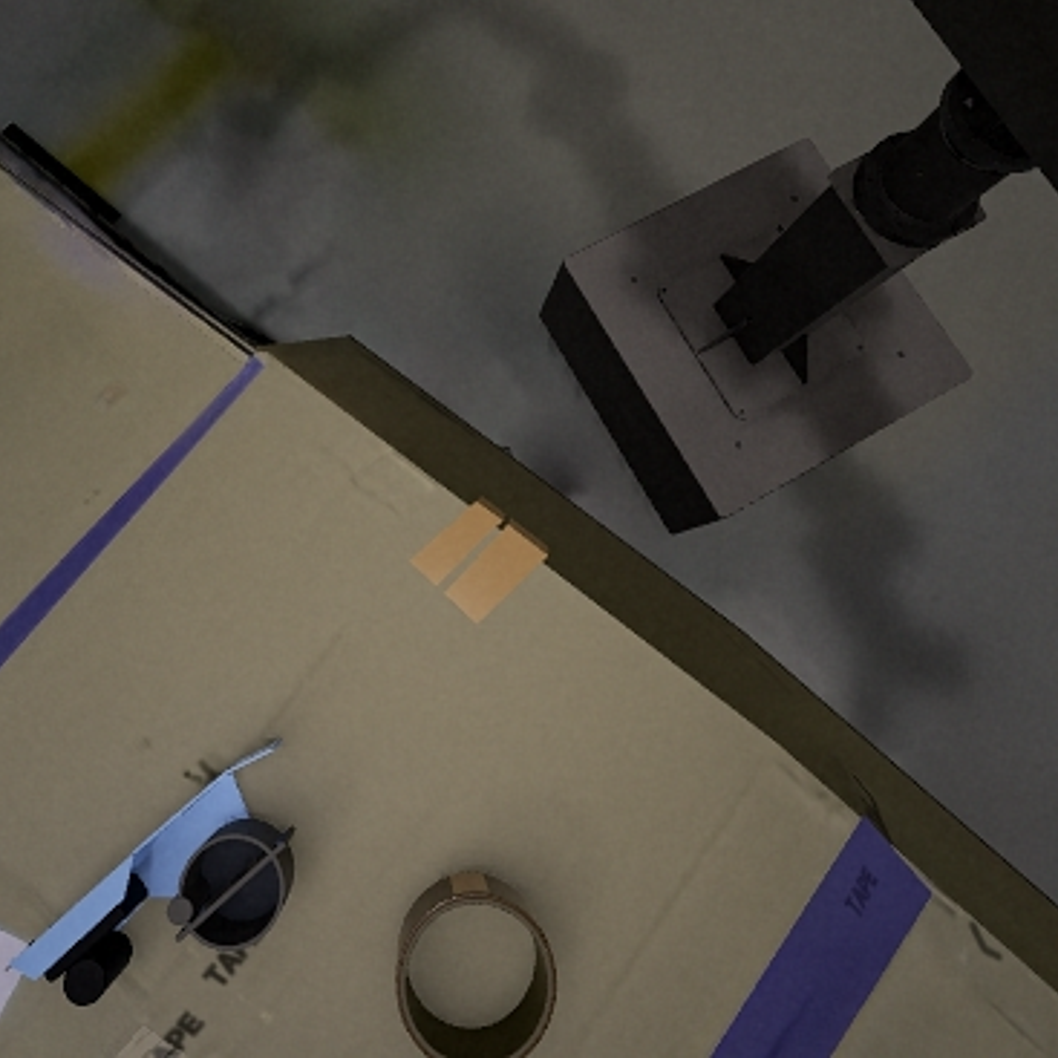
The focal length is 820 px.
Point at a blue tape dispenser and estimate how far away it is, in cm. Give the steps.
Pixel: (226, 863)
Opposite edges: (136, 847), (227, 951)
Apparent size = sqrt((227 - 136)**2 + (951 - 847)**2) = 138 px
Actual size ~ 8.4 cm
Distance from the camera = focal length * actual size / apparent size = 820 * 8.4 / 138 = 49.9 cm
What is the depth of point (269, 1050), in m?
0.531
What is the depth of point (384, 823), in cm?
56.6
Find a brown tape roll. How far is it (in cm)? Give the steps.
Pixel: (534, 1016)
Opposite edges: (394, 965), (555, 965)
Apparent size = 555 - 394 = 161 px
Actual size ~ 9.9 cm
Distance from the camera = focal length * actual size / apparent size = 820 * 9.9 / 161 = 50.4 cm
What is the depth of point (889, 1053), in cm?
54.3
